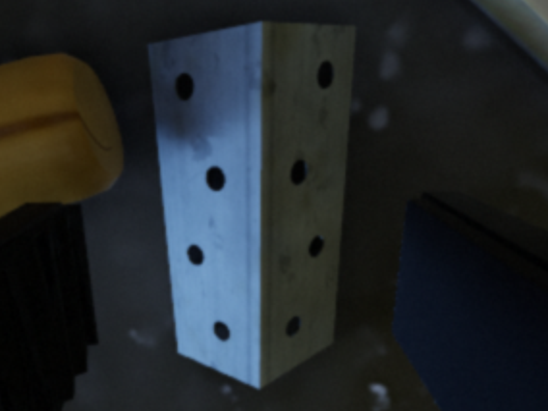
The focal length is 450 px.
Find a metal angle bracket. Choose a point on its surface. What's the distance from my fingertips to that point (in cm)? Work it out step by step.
Where the fingertips would meet: pixel (243, 274), depth ≈ 8.4 cm
Metal angle bracket: pixel (269, 91), depth ≈ 9.0 cm
Forward = object depth - fingertip depth = 9.0 - 8.4 = 0.6 cm
Right of the fingertips ≈ 0.5 cm
Down from the fingertips ≈ -3.6 cm
Distance = √(forward² + right² + down²) = √(0.6² + 0.5² + (-3.6)²) = 3.7 cm
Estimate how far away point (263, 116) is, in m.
0.090
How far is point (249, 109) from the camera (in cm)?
9.1
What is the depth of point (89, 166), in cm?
8.9
